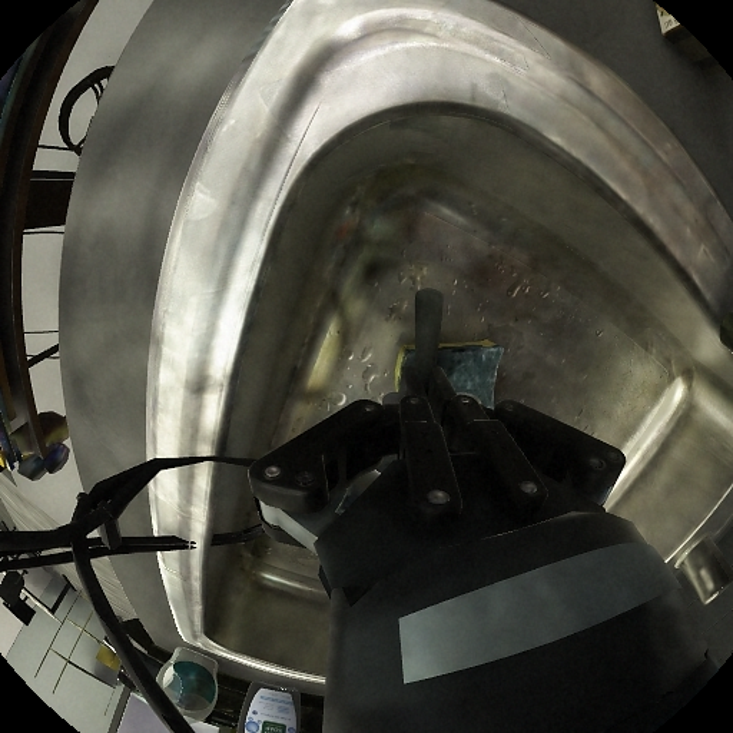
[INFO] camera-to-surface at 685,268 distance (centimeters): 7.3
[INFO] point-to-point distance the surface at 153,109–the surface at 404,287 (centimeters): 17.5
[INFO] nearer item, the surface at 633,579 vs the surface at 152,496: surface at 633,579
